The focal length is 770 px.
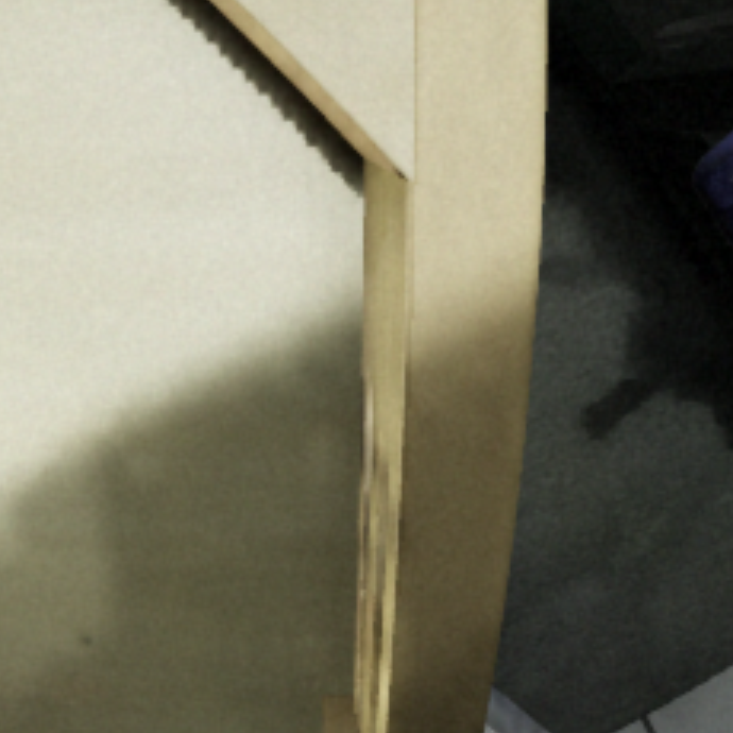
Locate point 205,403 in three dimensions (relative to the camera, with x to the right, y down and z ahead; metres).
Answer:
(-0.021, 0.005, 0.101)

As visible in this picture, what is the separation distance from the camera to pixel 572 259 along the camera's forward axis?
0.861 metres

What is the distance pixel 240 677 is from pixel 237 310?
6.0 centimetres

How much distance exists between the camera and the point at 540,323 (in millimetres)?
882

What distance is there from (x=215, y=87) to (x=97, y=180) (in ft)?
0.062

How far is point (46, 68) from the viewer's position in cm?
8.6

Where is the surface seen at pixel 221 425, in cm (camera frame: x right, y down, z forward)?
(-2.0, 0.8, 10.2)

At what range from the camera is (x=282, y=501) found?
0.347ft

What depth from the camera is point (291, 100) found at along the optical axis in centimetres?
9.0

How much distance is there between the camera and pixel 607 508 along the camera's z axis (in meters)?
0.964

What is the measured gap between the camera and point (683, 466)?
0.953 m

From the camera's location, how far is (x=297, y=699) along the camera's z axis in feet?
0.384

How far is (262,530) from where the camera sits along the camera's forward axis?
0.351ft

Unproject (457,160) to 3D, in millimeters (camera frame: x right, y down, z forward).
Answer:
(6, -13, 46)

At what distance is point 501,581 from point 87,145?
0.236ft
